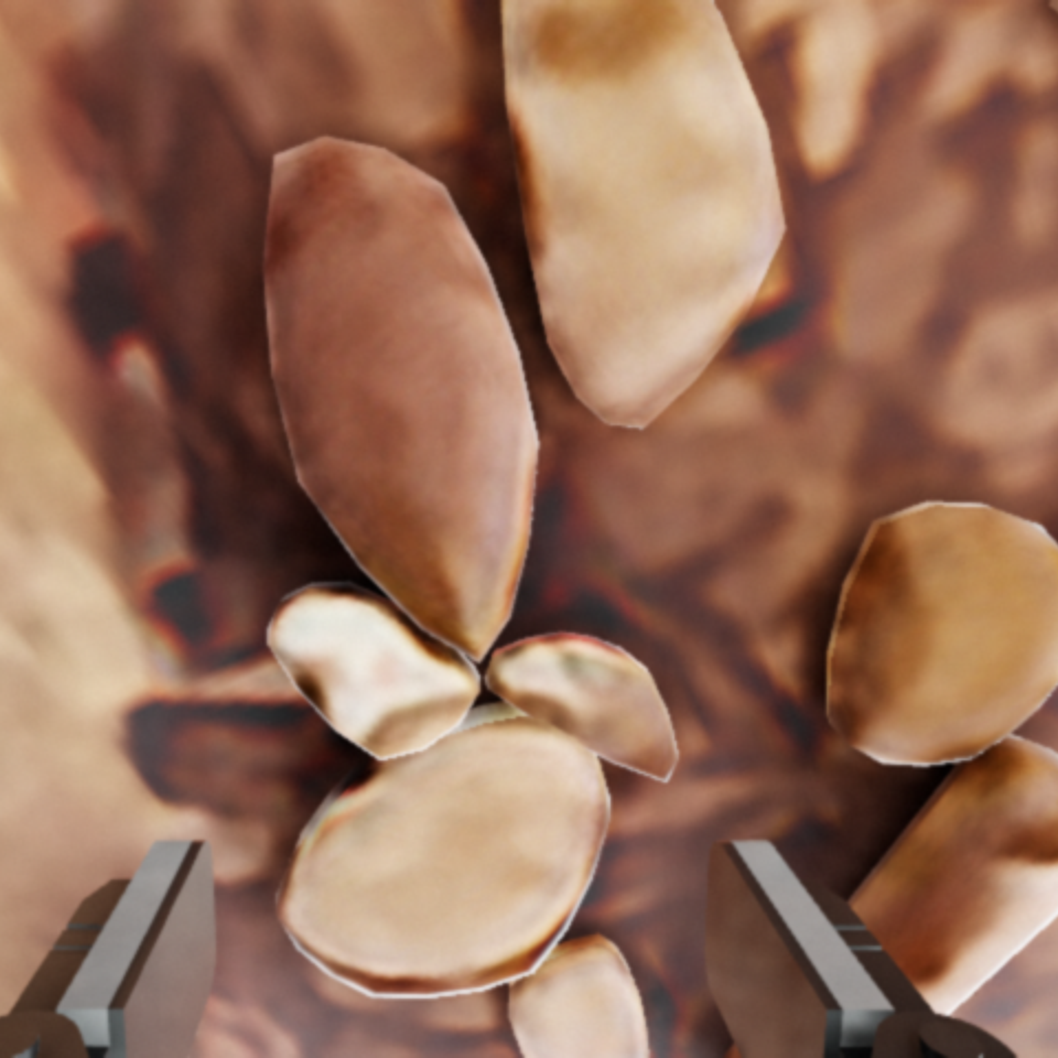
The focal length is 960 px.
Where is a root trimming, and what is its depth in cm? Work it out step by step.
Location: (415, 832)
Opposite edges: (328, 794), (572, 916)
Size in pixels = sqrt((572 - 328)**2 + (916 - 794)**2) = 273 px
Actual size ~ 4.0 cm
Distance from the camera = focal length * actual size / size in pixels = 960 * 4.0 / 273 = 14.1 cm
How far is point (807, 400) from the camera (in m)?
0.12
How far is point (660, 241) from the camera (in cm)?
10.4
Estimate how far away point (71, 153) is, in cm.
10.8
